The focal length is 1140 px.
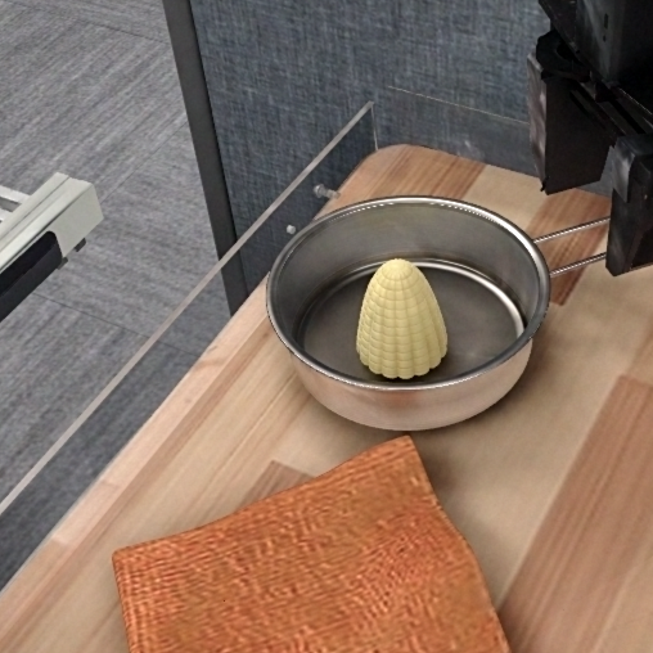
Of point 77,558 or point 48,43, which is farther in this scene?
point 48,43

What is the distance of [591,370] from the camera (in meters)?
0.390

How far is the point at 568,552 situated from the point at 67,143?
4.288 ft

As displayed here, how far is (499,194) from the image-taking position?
1.508ft

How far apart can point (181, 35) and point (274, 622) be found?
34.0 cm

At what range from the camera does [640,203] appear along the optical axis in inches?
13.28

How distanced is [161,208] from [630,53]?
3.722 ft

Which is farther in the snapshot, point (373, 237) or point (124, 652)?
point (373, 237)

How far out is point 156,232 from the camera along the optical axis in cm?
139.6

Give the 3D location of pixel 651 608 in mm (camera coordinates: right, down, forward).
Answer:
(94, 81, 325)

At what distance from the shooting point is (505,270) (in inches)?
16.24

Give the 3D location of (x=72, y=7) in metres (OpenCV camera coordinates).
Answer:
(-0.392, -0.494, 1.790)

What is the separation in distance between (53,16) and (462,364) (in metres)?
1.537

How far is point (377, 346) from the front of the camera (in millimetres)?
386

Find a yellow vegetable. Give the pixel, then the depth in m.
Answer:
[399,325], 0.378 m

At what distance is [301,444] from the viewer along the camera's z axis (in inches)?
14.96

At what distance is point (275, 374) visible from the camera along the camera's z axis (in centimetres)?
40.3

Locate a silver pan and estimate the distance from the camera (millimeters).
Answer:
(503,297), 415 millimeters

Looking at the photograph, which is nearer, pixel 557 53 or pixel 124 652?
pixel 124 652
